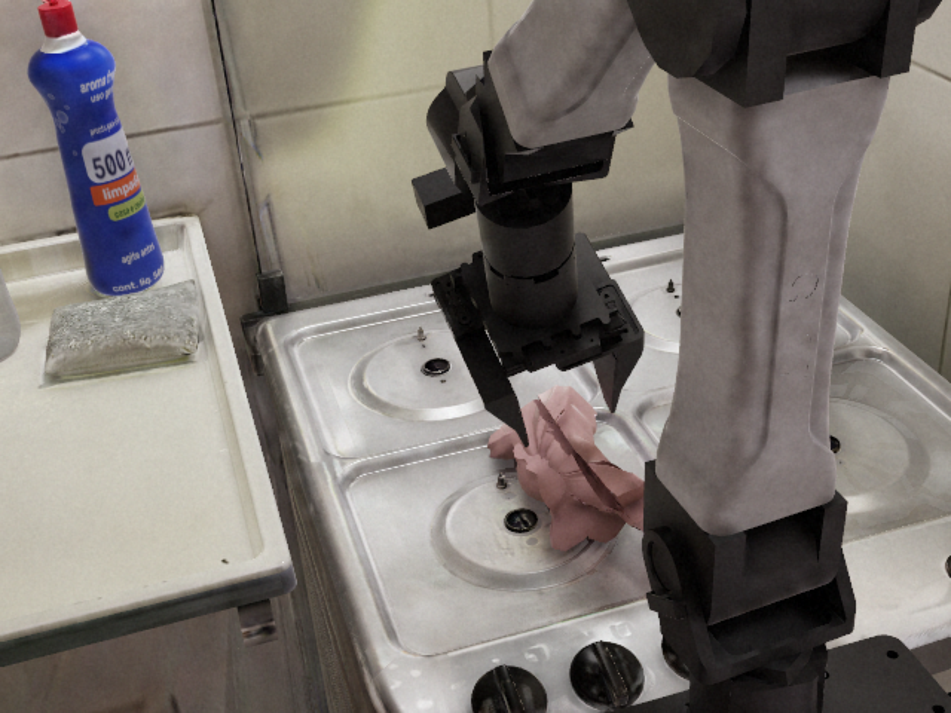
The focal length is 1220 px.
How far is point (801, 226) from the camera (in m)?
0.44
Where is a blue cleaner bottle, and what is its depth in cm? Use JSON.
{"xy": [83, 150], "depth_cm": 100.3}
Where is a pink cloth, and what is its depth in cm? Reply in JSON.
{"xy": [562, 444], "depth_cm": 88.1}
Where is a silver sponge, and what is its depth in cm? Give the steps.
Position in the image: (107, 326)
Opposite edges: (46, 347), (200, 316)
Apparent span = √((200 − 46)² + (347 − 316)²) = 157 px
True span ≈ 12.0 cm
Depth = focal length × true span ÷ apparent span = 1220 × 12.0 ÷ 157 = 93.2 cm
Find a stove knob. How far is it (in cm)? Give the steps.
Position in the image: (623, 678)
Opposite edges: (581, 650), (632, 702)
Apparent span = √((632 − 581)² + (702 − 650)²) = 73 px
True span ≈ 4.4 cm
Depth = focal length × true span ÷ apparent span = 1220 × 4.4 ÷ 73 = 73.5 cm
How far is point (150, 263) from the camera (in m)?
1.07
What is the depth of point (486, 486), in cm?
92.7
